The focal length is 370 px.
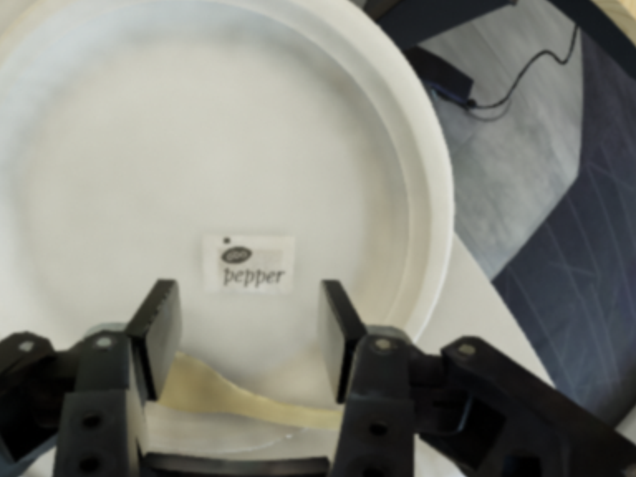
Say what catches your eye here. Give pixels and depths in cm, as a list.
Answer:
- small white packet (252, 275): 15.1 cm
- cream spoon (184, 386): 16.3 cm

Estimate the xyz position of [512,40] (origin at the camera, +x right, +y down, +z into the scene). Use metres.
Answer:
(0.677, -0.622, 0.987)

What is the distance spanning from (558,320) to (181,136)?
1.733m

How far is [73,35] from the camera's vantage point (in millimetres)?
100

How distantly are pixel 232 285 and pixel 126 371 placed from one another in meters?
0.090

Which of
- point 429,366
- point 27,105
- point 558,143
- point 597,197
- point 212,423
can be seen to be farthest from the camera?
point 597,197

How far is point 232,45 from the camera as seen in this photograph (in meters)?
0.124

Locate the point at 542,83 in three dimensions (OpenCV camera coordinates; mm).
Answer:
(809, -502, 1047)

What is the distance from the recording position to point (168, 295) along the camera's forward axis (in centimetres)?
10.0

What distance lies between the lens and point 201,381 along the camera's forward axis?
0.529 feet

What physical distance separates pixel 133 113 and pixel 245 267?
78 mm

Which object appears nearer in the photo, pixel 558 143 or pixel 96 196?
pixel 96 196

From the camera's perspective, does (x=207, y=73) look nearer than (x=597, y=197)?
Yes

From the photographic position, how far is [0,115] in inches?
4.00

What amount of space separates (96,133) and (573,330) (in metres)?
1.909

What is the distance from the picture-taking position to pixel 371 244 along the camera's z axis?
0.516 ft

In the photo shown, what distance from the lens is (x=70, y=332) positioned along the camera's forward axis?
0.150 m

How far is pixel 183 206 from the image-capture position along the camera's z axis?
0.141 metres
